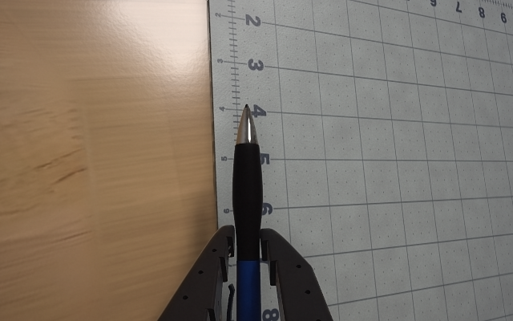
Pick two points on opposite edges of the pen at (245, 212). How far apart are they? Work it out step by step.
Actual size: about 1.1 cm
Opposite edges: (233, 212), (262, 212)
Size in the image = 262 - 233 = 29 px
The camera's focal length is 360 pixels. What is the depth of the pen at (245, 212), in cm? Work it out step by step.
Distance from the camera = focal length * actual size / size in the image = 360 * 1.1 / 29 = 13.7 cm
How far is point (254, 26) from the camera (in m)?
0.196
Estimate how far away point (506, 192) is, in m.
0.254
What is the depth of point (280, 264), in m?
0.119
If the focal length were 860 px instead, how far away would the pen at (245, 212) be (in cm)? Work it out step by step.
Distance from the camera = focal length * actual size / size in the image = 860 * 1.1 / 29 = 32.6 cm
